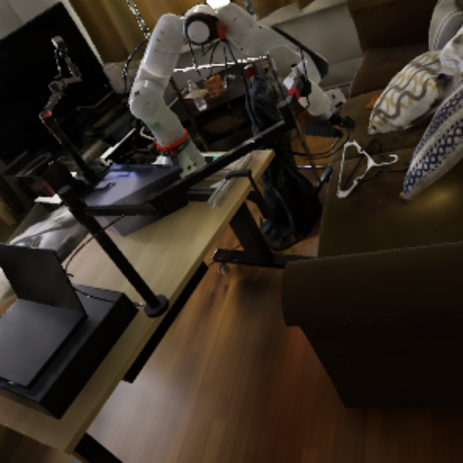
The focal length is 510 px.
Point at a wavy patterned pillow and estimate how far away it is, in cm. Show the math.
Position in the image: (393, 108)
Endpoints: (374, 134), (443, 65)
Apparent size = sqrt((443 - 374)^2 + (134 - 65)^2) = 98 px
Real size: about 41.4 cm
Depth = focal length * real size / apparent size = 510 * 41.4 / 98 = 215.4 cm
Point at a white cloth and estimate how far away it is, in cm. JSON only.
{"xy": [460, 52], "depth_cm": 190.5}
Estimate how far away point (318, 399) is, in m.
1.969
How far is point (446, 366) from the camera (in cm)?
161.6
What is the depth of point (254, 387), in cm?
211.1
